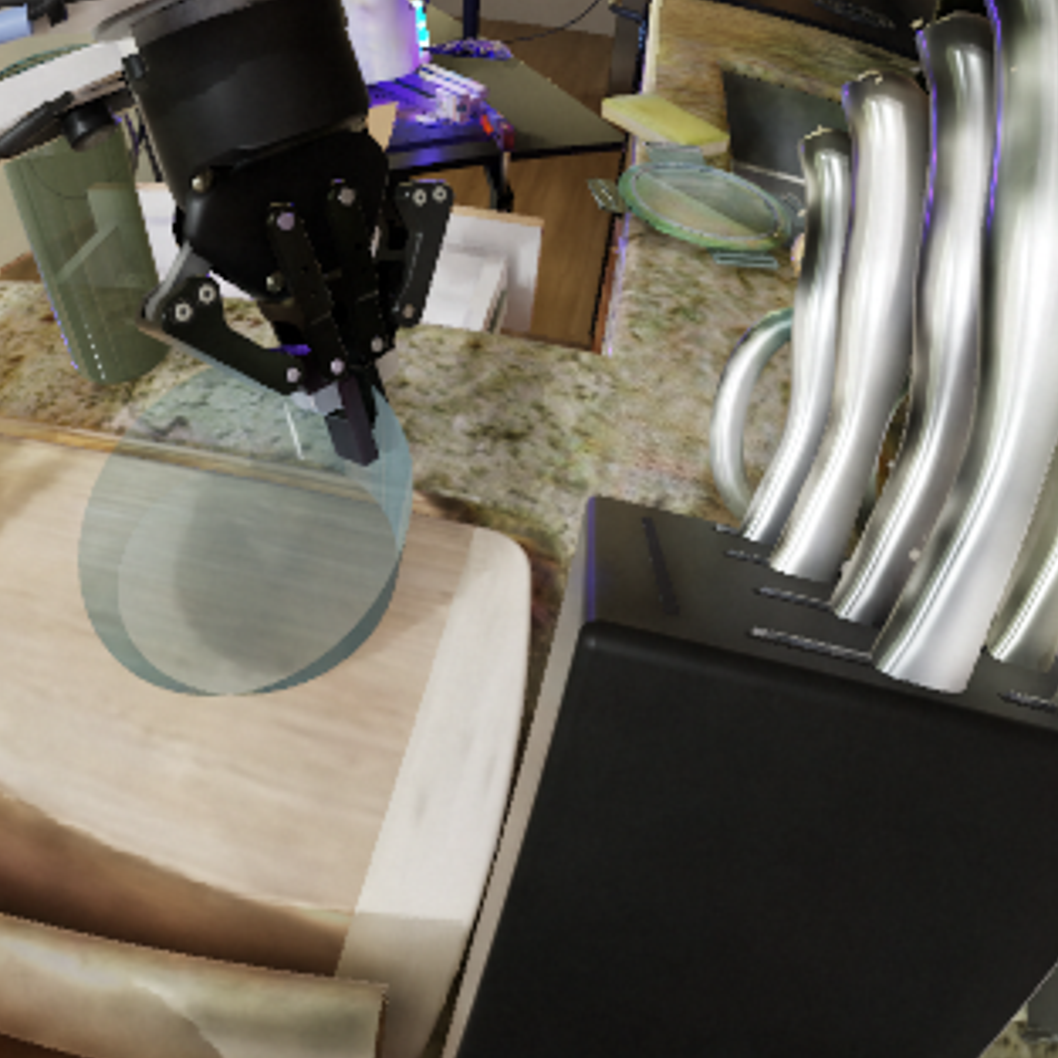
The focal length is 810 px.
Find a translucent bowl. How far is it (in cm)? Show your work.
Location: (190, 579)
Edge pixels: (84, 519), (401, 553)
Size in the image = sqrt((401 - 84)**2 + (553 - 519)**2) = 319 px
Real size ~ 13.4 cm
Distance from the camera = focal length * real size / size in the image = 810 * 13.4 / 319 = 34.0 cm
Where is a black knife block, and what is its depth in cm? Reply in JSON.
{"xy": [731, 846], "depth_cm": 13.0}
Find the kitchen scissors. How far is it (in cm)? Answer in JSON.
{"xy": [735, 478], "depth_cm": 22.9}
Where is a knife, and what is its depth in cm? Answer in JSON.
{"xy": [1049, 275], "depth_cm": 9.0}
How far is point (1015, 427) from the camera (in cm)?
10.2
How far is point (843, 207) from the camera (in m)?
0.16
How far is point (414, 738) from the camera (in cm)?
31.1
